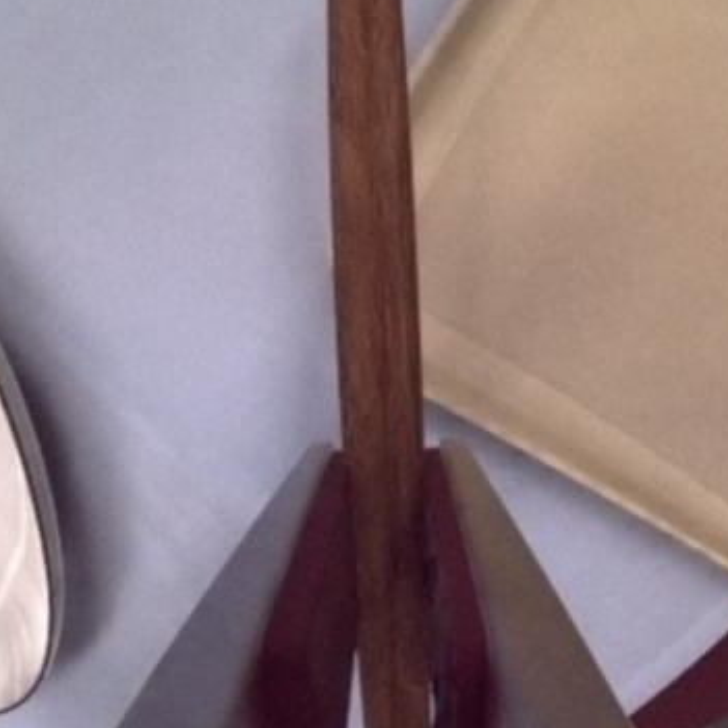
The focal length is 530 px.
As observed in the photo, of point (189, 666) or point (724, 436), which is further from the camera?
point (724, 436)

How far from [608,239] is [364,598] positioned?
106 millimetres

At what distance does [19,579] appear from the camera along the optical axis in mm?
140

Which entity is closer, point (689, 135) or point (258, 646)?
point (258, 646)

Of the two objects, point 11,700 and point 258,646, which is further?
point 11,700

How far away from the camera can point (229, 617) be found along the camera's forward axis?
3.1 centimetres

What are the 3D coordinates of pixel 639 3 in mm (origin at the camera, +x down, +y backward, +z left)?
(-107, -112, -74)

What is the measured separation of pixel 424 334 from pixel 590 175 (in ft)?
0.197

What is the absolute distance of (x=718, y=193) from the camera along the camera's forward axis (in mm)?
118

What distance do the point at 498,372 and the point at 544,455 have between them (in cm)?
2.4

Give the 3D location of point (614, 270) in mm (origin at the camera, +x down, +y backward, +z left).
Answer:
(-26, -123, -63)

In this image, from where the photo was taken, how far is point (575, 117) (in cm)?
11.9

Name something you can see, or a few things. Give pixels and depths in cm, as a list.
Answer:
- brown wooden chopstick (413, 691): 6.7 cm

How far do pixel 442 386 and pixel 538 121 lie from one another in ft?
0.237

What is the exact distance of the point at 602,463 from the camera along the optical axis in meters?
0.127

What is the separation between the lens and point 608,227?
12.2 cm

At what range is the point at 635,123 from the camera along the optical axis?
0.385 ft

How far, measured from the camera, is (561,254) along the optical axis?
0.124 metres
